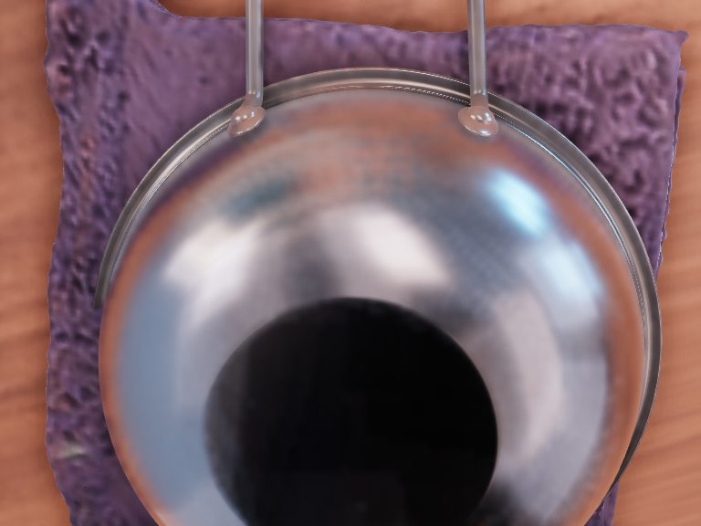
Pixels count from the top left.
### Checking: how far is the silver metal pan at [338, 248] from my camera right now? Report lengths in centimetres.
approximately 10.0 cm

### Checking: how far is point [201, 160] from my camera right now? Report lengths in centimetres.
approximately 11.6 cm

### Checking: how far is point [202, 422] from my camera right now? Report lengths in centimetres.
approximately 10.6 cm

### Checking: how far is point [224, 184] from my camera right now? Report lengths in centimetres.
approximately 10.8 cm

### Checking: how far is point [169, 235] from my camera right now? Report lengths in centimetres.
approximately 11.0 cm

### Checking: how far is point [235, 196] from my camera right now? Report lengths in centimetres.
approximately 10.6 cm

